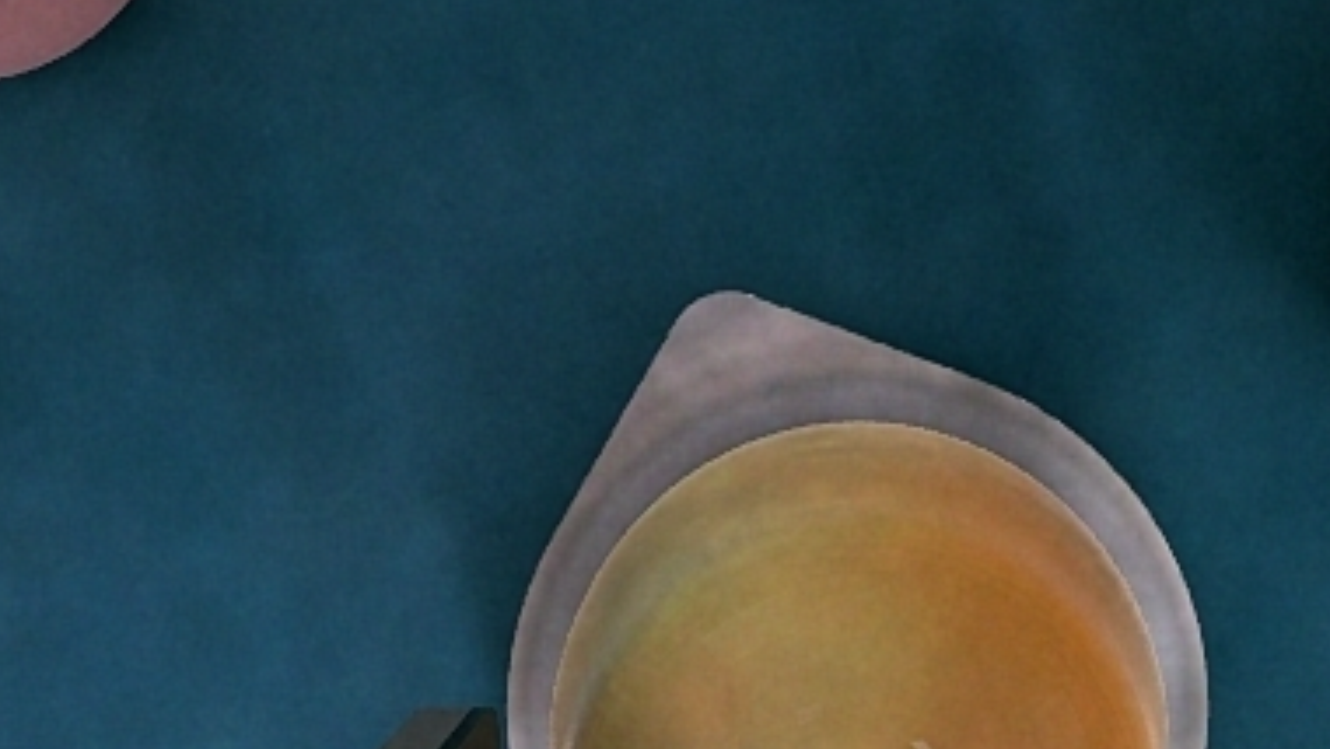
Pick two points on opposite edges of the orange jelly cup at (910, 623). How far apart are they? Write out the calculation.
Real size ≈ 8.6 cm
Edges: (518, 623), (1196, 623)
Size in pixels = 1196 - 518 = 678 px
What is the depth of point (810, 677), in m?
0.146
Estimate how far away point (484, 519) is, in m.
0.197
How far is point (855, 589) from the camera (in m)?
0.150
